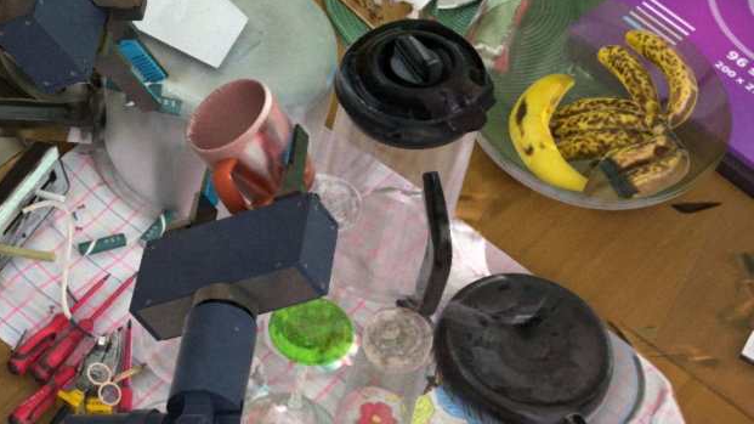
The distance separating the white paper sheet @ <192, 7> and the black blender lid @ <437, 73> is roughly 0.3 m.
